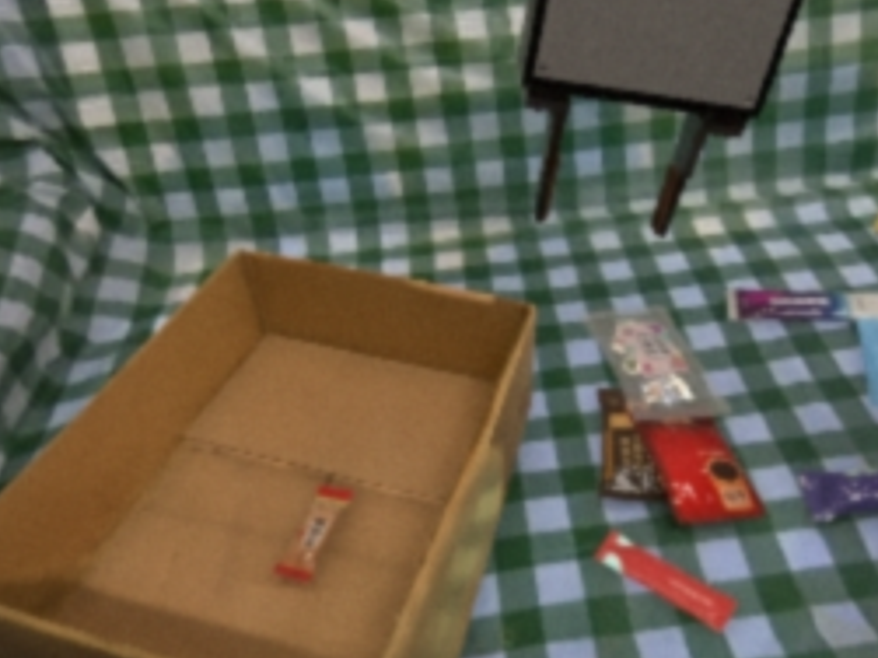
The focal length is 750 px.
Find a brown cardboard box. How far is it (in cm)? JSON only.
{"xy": [278, 376], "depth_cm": 65.2}
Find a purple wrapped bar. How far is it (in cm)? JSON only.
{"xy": [827, 502], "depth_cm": 54.1}
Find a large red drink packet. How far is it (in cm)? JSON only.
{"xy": [697, 495], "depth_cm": 54.6}
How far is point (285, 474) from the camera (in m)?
0.582
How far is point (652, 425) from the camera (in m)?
0.597
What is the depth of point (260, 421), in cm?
61.2
